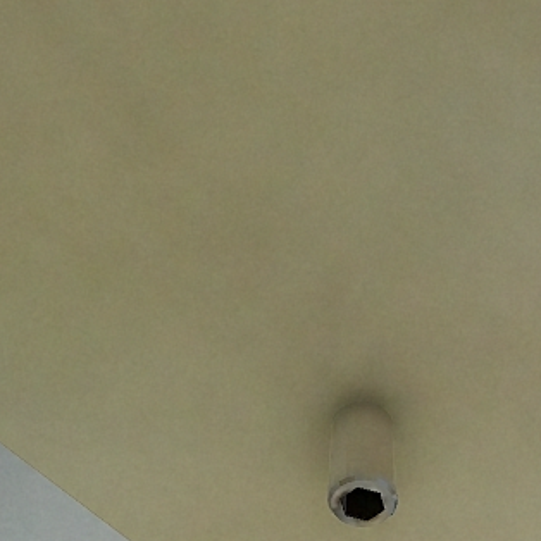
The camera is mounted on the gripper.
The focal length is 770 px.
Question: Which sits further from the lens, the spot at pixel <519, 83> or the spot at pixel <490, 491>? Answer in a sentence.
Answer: Comparing how far the spot at pixel <490, 491> and the spot at pixel <519, 83> are from the camera, the farther is the spot at pixel <490, 491>.

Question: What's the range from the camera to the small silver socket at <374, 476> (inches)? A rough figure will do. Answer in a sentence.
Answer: The small silver socket at <374, 476> appears at a camera distance of 5 inches.

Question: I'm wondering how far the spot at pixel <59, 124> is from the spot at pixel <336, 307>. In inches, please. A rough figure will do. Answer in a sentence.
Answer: The distance of the spot at pixel <336, 307> from the spot at pixel <59, 124> is about 2 inches.

